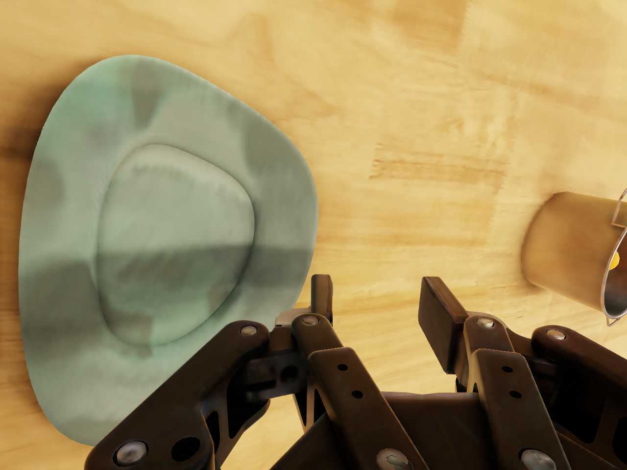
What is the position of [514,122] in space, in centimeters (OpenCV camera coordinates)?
(14.9, -8.4, 30.2)

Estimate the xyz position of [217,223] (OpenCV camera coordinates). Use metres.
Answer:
(-0.047, -0.006, 0.200)

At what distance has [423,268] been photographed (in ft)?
0.970

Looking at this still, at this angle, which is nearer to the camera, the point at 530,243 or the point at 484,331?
the point at 484,331

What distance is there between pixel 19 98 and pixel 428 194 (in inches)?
8.94

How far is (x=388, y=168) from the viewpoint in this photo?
0.251 metres

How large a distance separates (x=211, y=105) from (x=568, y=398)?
163 mm

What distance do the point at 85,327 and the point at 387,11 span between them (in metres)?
0.216

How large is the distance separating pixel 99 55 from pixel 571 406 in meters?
0.206

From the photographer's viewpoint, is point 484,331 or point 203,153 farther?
point 203,153

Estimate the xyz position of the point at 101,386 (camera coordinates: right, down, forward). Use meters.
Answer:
(-0.094, 0.067, 0.181)

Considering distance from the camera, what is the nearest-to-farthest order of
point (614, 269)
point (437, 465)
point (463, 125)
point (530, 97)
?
point (437, 465) → point (463, 125) → point (530, 97) → point (614, 269)

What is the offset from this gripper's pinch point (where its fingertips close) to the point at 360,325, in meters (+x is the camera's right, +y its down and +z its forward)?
(0.006, 0.036, 0.106)

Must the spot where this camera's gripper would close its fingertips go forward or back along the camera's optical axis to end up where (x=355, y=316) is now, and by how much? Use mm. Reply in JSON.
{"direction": "forward", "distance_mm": 102}

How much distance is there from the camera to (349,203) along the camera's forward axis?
0.800ft

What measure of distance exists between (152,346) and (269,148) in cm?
11.3

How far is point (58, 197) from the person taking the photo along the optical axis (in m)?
0.149

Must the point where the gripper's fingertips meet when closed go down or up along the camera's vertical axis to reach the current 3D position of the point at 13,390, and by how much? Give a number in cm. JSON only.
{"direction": "down", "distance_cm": 4.2}

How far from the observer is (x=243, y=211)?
0.206 m

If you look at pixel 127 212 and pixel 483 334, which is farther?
pixel 127 212

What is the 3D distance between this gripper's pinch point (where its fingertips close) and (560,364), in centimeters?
7.3

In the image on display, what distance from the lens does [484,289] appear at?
0.344 meters

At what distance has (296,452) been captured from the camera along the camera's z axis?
80 mm

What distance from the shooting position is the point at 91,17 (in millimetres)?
154

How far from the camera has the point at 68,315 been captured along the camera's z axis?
165mm

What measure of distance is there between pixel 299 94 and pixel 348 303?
13.4cm

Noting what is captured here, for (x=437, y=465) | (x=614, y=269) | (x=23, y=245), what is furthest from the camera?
(x=614, y=269)
